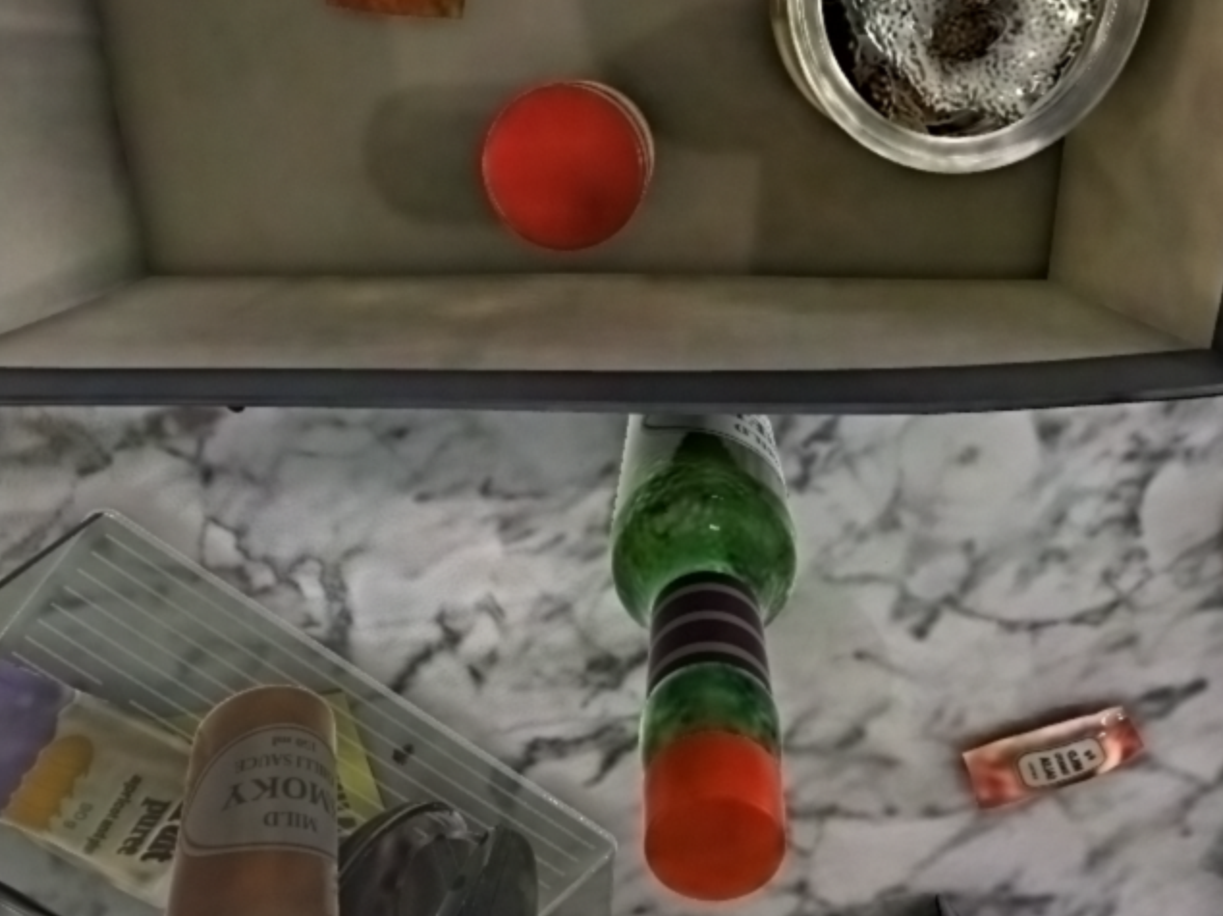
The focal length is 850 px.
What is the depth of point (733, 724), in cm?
14.6
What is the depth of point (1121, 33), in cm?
20.7
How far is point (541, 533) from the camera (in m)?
0.318
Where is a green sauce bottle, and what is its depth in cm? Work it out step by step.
Position in the image: (739, 542)
Edge pixels: (617, 595), (788, 595)
Apparent span = 788 - 617 = 171 px
Physical span ~ 4.2 cm
Depth = focal length * physical span / apparent span = 850 * 4.2 / 171 = 20.9 cm
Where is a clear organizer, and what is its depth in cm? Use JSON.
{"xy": [193, 756], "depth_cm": 25.8}
